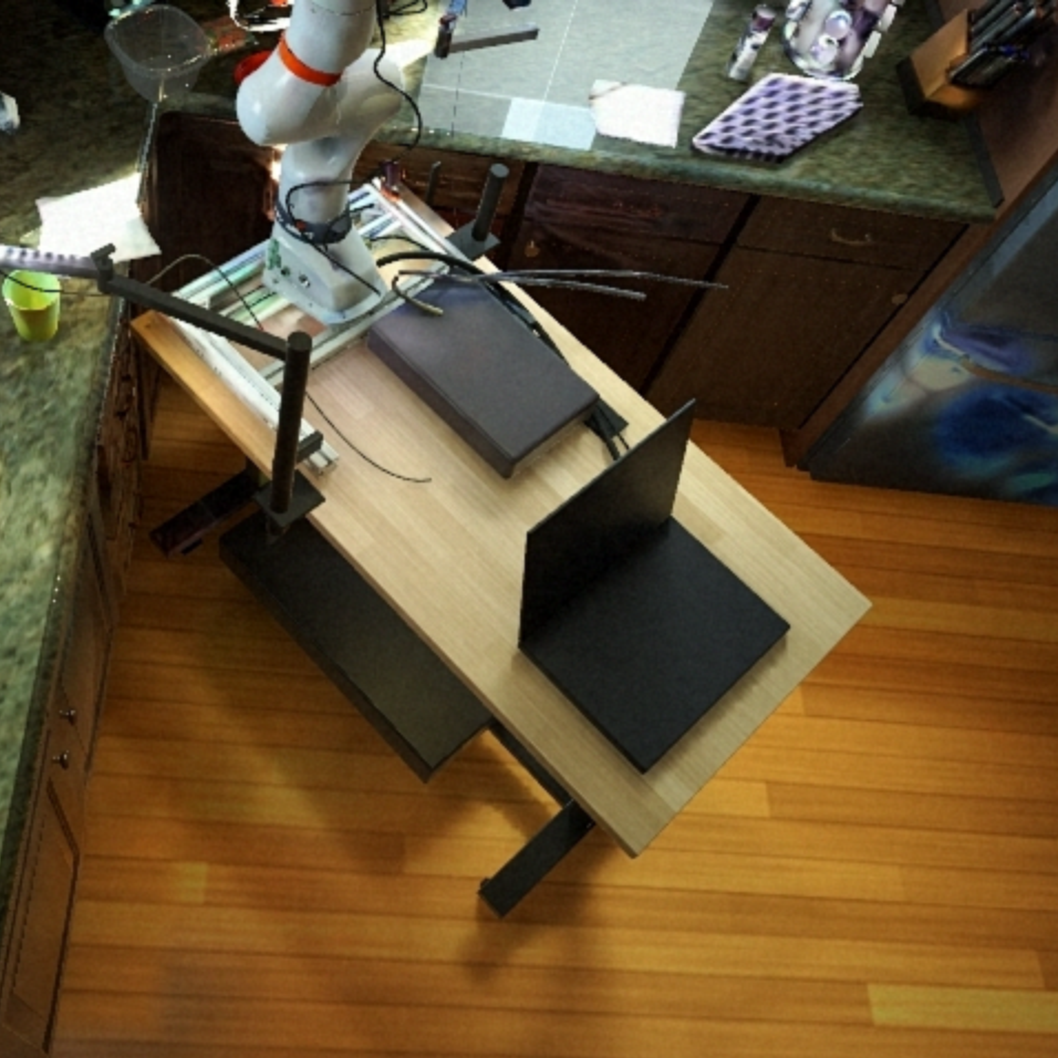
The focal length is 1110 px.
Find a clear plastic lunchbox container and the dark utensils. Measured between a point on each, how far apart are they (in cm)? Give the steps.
Clear plastic lunchbox container: pixel (147, 52), depth ~ 199.1 cm
Dark utensils: pixel (1025, 21), depth ~ 201.0 cm
Difference in the image plane ~ 158.2 cm
Depth difference = 201.0 - 199.1 = 1.9 cm
Total distance = sqrt(difference in the image plane**2 + depth difference**2) = sqrt(158.2**2 + 1.9**2) = 158.2 cm
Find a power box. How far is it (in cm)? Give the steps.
Location: (452, 361)
Edges: (414, 305), (557, 442)
Span in pixels = sqrt((557 - 414)**2 + (442 - 305)**2) = 198 px
Actual span ~ 33.6 cm
Distance = focal length * actual span / span in pixels = 1110 * 33.6 / 198 = 188.4 cm
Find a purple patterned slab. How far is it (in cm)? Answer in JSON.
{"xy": [775, 122], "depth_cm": 216.0}
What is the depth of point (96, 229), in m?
1.793
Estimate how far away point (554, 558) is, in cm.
155.9
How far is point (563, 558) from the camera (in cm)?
158.2
